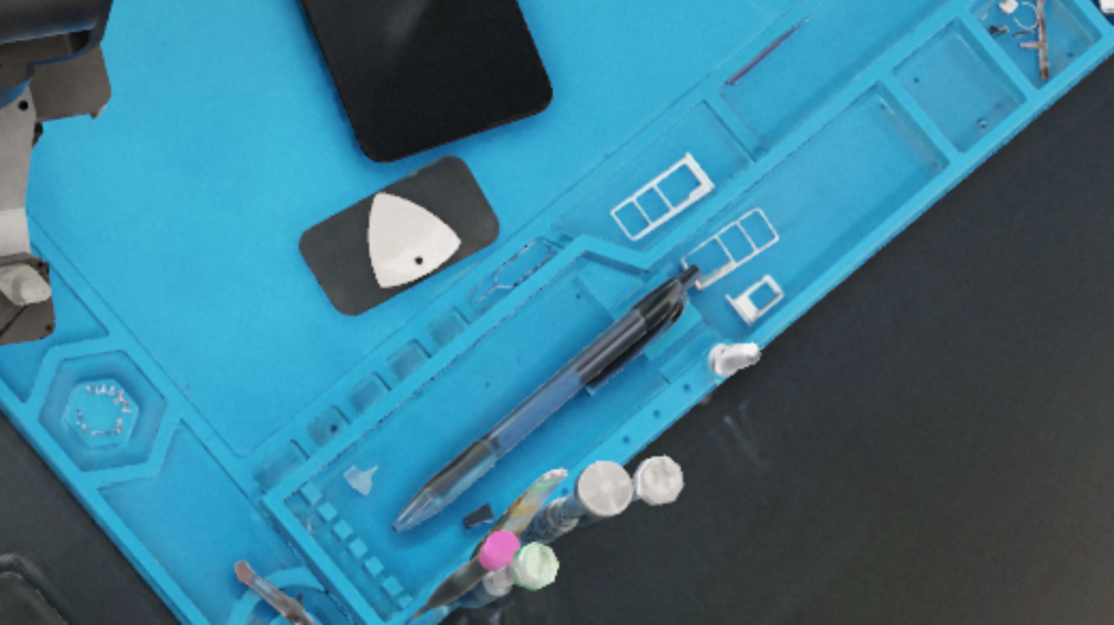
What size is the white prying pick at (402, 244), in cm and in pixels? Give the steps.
Real size ~ 2.8 cm
Opposite edges: (371, 213), (428, 270)
Size in the image = sqrt((428 - 371)**2 + (270 - 213)**2) = 81 px
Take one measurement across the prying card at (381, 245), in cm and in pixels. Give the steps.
Real size ~ 7.0 cm
Opposite edges: (316, 281), (482, 192)
Size in the image = sqrt((482 - 316)**2 + (281 - 192)**2) = 188 px
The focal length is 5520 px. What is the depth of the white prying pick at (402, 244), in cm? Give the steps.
Depth = focal length * real size / size in the image = 5520 * 2.8 / 81 = 190.8 cm
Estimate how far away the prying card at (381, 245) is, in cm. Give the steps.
Depth = focal length * real size / size in the image = 5520 * 7.0 / 188 = 205.5 cm
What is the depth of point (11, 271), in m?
1.757
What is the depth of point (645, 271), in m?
1.952
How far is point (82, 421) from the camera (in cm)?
188.0
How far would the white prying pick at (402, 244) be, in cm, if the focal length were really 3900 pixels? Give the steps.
Depth = focal length * real size / size in the image = 3900 * 2.8 / 81 = 134.8 cm
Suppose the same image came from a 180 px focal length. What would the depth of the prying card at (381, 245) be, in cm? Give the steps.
Depth = focal length * real size / size in the image = 180 * 7.0 / 188 = 6.7 cm
